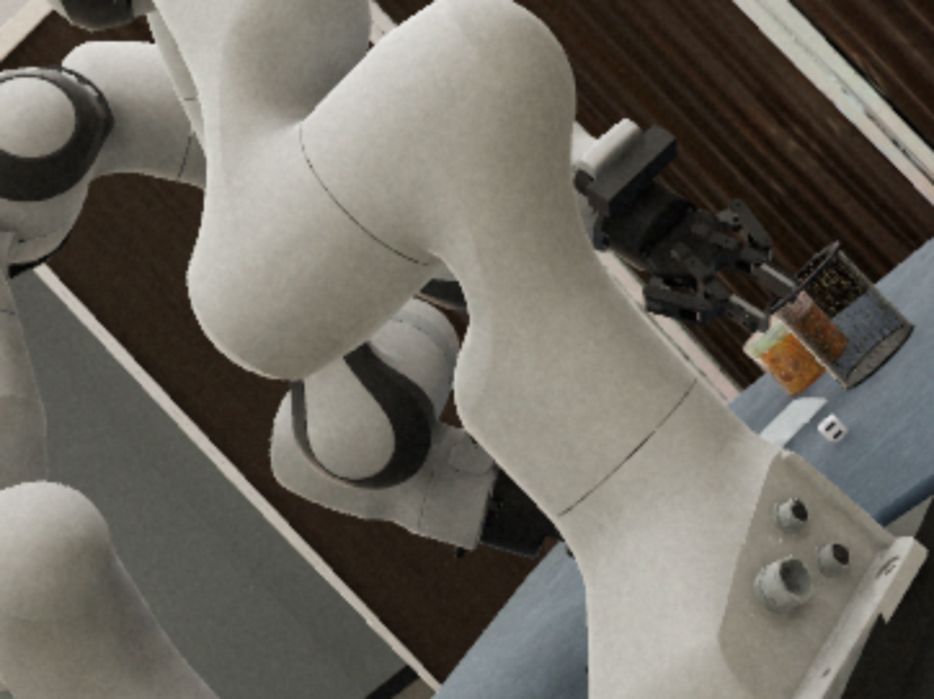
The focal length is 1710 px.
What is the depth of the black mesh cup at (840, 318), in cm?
145.0
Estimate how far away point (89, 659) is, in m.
1.139
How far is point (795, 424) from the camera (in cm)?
149.8
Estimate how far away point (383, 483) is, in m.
1.229
